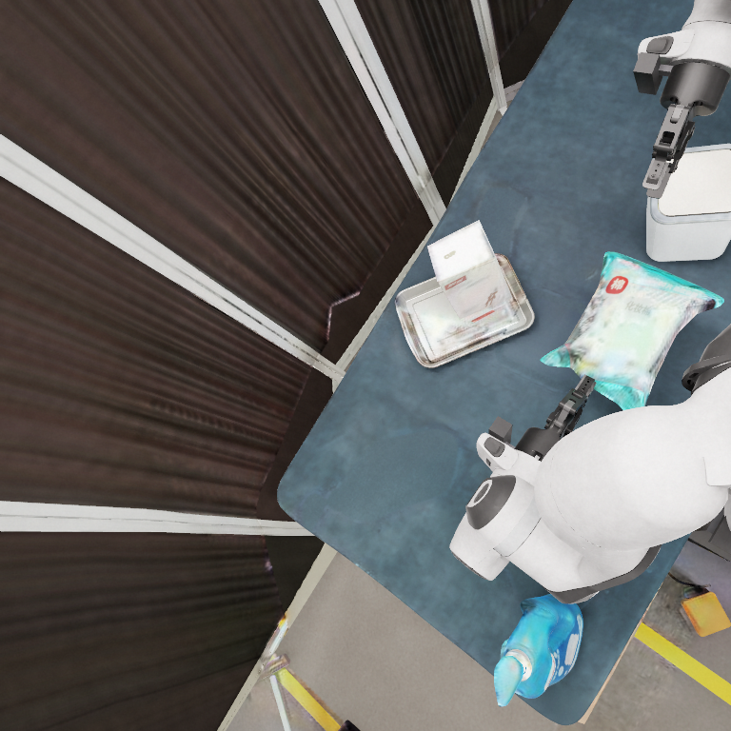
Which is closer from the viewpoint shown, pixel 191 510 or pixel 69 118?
pixel 69 118

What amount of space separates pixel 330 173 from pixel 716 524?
1148 mm

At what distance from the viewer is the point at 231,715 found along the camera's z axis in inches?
58.72

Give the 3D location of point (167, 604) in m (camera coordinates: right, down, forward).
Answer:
(-0.396, 0.479, 1.122)

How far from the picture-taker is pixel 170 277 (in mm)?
1213

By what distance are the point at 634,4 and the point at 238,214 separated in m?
0.998

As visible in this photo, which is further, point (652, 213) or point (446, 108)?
point (446, 108)

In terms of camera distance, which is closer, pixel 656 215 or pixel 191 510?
pixel 656 215

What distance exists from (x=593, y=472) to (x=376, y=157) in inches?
52.44

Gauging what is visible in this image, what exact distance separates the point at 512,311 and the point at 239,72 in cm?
72.5

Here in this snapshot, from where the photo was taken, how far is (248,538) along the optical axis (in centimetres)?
131.2

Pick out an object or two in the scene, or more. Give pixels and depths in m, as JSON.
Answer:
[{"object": "yellow-orange block", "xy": [700, 611], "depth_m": 1.462}, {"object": "white cardboard box", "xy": [484, 286], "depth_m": 1.081}, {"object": "silver metal tray", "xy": [421, 327], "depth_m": 1.211}]

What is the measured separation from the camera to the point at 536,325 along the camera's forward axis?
3.688 feet

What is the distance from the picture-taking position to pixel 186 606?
1177 millimetres

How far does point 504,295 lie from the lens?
113.7 cm

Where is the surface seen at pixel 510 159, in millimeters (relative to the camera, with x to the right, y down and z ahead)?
(323, -458, 1246)

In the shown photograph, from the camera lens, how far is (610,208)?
113.4 centimetres

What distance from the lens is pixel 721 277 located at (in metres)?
1.026
